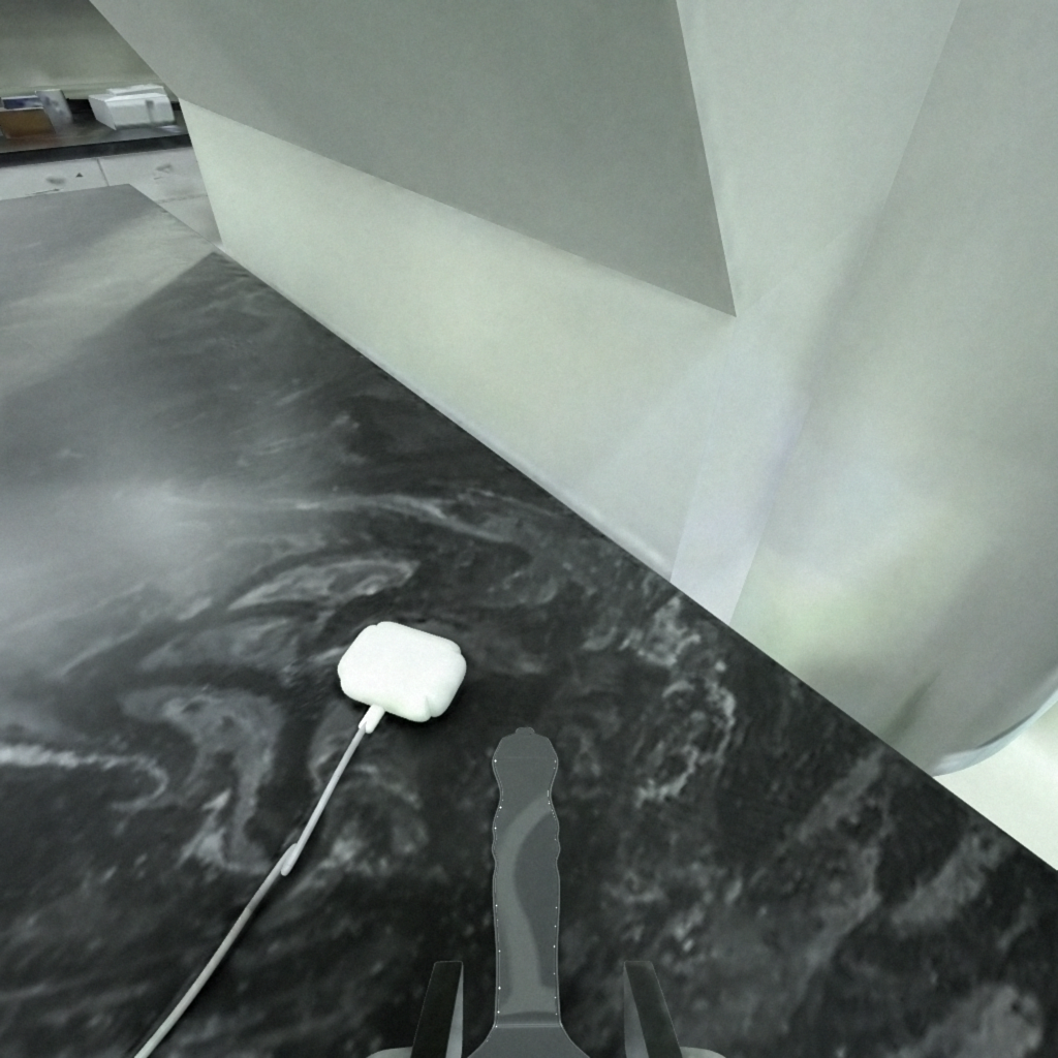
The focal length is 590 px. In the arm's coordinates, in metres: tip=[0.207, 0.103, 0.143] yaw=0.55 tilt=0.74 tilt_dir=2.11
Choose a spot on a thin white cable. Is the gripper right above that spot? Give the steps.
Thin white cable: at (296, 850)
Spot straight below the gripper: (539, 1036)
Error right in the picture ≈ -0.096 m
Error up in the picture ≈ 0.058 m
Picture right, in the arm's axes = (cos(yaw), sin(yaw)) = (cos(0.55), sin(0.55)) = (0.853, 0.523)
Picture up, in the arm's axes = (-sin(yaw), cos(yaw)) = (-0.523, 0.853)
Move = error right · picture right + error up · picture up = -0.096 · (0.853, 0.523) + 0.058 · (-0.523, 0.853) = (-0.112, -0.001) m
Goal = tip + move = (0.207, 0.103) + (-0.112, -0.001) = (0.095, 0.102) m
Distance to move = √((-0.112)² + (-0.001)²) = 0.112 m
Lined up (within 0.02 m)? 0.112 ≥ 0.02, so no
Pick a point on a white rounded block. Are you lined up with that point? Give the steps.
White rounded block: at (415, 671)
Spot straight below the gripper: (539, 1036)
Error right in the picture ≈ -0.056 m
Error up in the picture ≈ 0.132 m
Picture right, in the arm's axes = (cos(yaw), sin(yaw)) = (cos(0.55), sin(0.55)) = (0.853, 0.523)
Picture up, in the arm's axes = (-sin(yaw), cos(yaw)) = (-0.523, 0.853)
Move = error right · picture right + error up · picture up = -0.056 · (0.853, 0.523) + 0.132 · (-0.523, 0.853) = (-0.117, 0.083) m
Goal = tip + move = (0.207, 0.103) + (-0.117, 0.083) = (0.090, 0.186) m
Distance to move = √((-0.117)² + 0.083²) = 0.143 m
Lined up (within 0.02 m)? 0.143 ≥ 0.02, so no
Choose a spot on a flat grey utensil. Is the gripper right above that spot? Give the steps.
Flat grey utensil: at (528, 779)
Spot straight below the gripper: (539, 1036)
Error right in the picture ≈ -0.003 m
Error up in the picture ≈ 0.084 m
Picture right, in the arm's axes = (cos(yaw), sin(yaw)) = (cos(0.55), sin(0.55)) = (0.853, 0.523)
Picture up, in the arm's axes = (-sin(yaw), cos(yaw)) = (-0.523, 0.853)
Move = error right · picture right + error up · picture up = -0.003 · (0.853, 0.523) + 0.084 · (-0.523, 0.853) = (-0.046, 0.070) m
Goal = tip + move = (0.207, 0.103) + (-0.046, 0.070) = (0.161, 0.173) m
Distance to move = √((-0.046)² + 0.070²) = 0.084 m
Lined up (within 0.02 m)? 0.084 ≥ 0.02, so no
